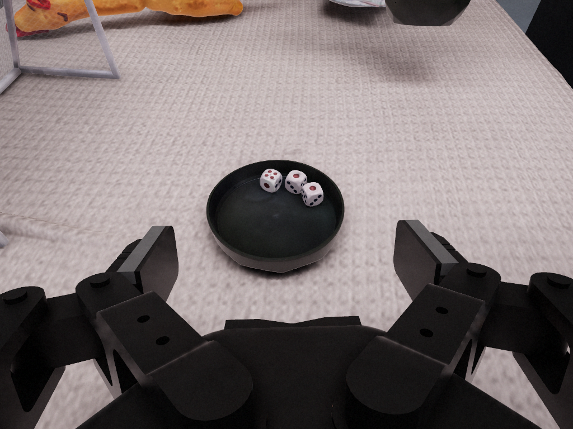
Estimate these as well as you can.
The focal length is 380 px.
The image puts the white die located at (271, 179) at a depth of 0.240 m.
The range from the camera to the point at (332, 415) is 0.061 m.
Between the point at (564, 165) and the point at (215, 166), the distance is 0.257 m.
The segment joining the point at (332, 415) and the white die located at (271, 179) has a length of 0.187 m.
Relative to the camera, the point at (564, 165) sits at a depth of 0.279 m.
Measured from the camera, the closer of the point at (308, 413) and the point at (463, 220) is the point at (308, 413).
